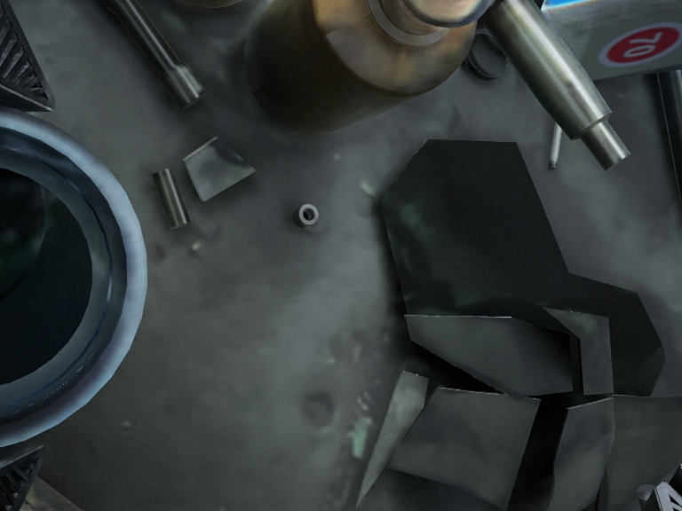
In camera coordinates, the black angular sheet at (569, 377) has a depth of 13.1 inches.
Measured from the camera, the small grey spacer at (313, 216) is 12.7 inches away.
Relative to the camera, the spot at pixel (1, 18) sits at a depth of 6.2 inches.
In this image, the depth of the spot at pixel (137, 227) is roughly 6.8 inches.
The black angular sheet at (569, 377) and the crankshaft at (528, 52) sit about 5.2 inches from each other.
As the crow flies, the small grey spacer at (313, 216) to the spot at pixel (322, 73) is 3.1 inches.
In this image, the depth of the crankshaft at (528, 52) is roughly 11.8 inches.
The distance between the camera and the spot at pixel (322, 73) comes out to 10.1 inches.
